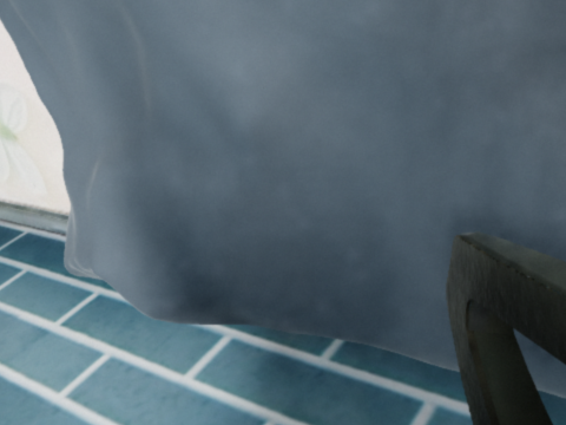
Prompt: hey which is further back, point (179, 394) or point (447, 348)
Return JSON.
Response: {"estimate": "point (179, 394)"}

Prompt: In this picture, how far from the camera is point (22, 182), in millimetres? Return JSON.
Response: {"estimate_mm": 442}

Prompt: Next, the distance between point (22, 182) and point (179, 394). Report lengths in millimetres. Return JSON.
Response: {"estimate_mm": 195}

Prompt: Based on this photo, what's the distance between point (534, 74) and point (171, 77), in millimetres? Return JSON.
Response: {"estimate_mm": 95}

Prompt: How far from the camera would you say point (171, 77) is, in millimetres? Return JSON.
Response: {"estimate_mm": 179}

